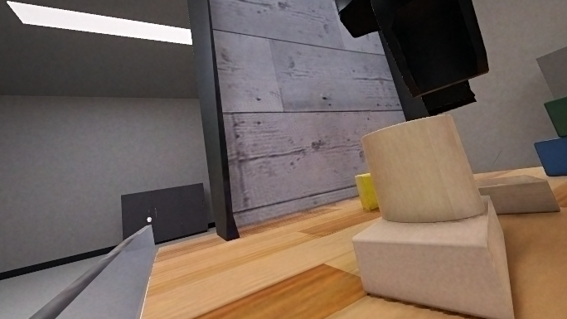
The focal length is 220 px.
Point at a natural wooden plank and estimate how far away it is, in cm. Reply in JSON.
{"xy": [473, 264], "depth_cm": 4.4}
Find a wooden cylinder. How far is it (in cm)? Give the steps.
Pixel: (404, 167)
Endpoints: (408, 121), (435, 221)
Size in pixels = sqrt((435 - 408)^2 + (221 - 121)^2) = 104 px
Physical size ≈ 3.0 cm
Depth = focal length * physical size / size in pixels = 220 * 3.0 / 104 = 6.3 cm
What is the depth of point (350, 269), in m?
0.077
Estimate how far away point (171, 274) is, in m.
0.109
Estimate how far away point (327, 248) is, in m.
0.105
